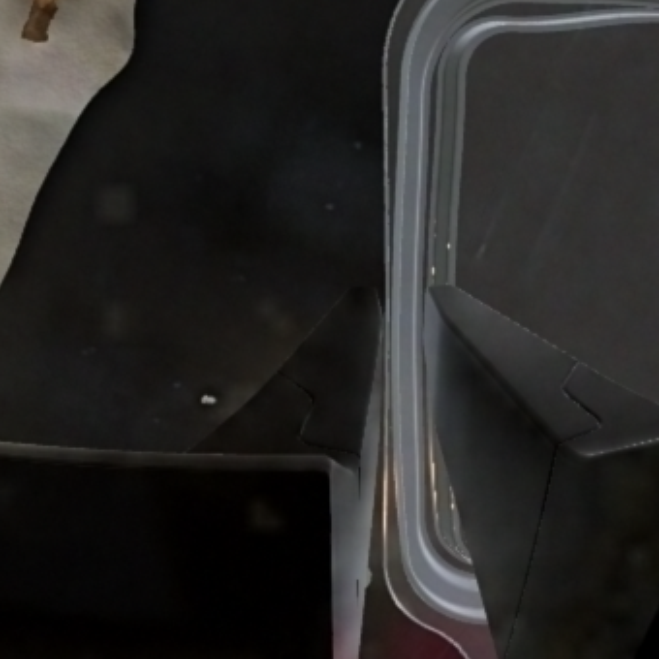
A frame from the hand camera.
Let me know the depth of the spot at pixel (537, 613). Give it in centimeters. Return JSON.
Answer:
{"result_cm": 6.8}
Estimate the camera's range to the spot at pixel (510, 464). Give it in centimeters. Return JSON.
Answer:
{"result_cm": 7.3}
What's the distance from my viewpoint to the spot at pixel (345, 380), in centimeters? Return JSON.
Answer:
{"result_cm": 7.5}
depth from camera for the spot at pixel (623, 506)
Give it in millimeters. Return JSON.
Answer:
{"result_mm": 50}
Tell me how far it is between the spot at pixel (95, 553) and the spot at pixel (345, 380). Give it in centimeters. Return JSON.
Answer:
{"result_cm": 3.9}
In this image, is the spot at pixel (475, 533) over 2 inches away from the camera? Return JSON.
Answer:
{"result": true}
